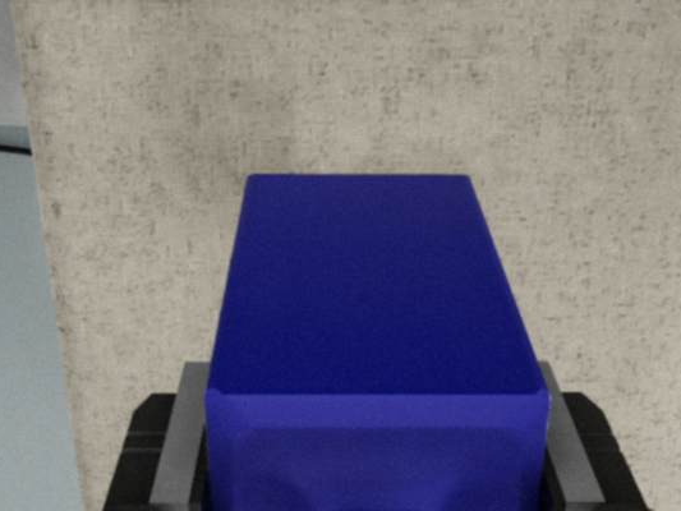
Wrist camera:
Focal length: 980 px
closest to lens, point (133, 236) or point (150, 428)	point (150, 428)
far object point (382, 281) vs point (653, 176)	point (653, 176)
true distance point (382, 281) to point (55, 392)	1066 mm
